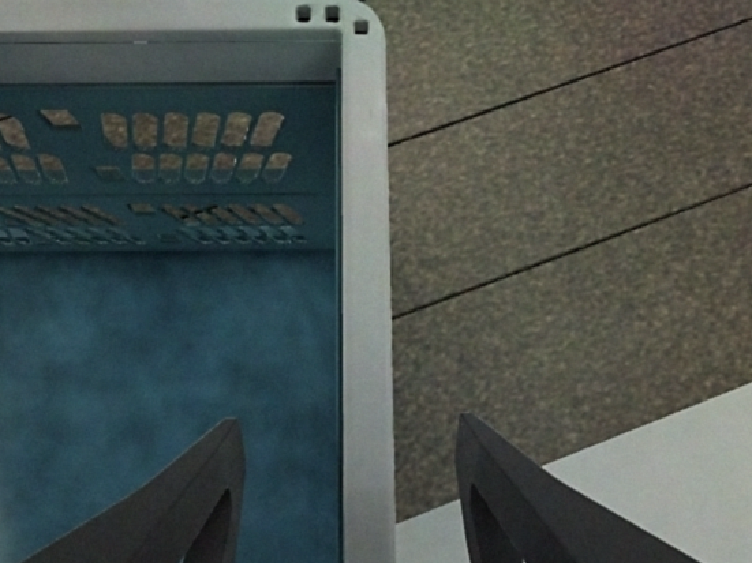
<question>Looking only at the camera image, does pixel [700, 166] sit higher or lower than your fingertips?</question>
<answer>higher</answer>
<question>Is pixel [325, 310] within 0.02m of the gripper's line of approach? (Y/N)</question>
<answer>N</answer>
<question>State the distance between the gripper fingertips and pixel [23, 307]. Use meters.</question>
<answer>0.211m</answer>
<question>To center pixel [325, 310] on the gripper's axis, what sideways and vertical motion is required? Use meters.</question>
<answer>0.010m left, then 0.043m down</answer>
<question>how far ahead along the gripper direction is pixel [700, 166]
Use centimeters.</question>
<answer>18.9cm</answer>
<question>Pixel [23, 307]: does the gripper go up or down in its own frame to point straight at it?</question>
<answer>down</answer>
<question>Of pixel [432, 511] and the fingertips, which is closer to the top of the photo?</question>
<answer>the fingertips</answer>
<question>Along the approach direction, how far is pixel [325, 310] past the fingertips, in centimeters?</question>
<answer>13.7cm</answer>
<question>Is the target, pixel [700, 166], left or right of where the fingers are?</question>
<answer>right</answer>
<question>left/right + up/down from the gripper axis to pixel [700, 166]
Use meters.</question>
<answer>0.179m right, then 0.011m up</answer>
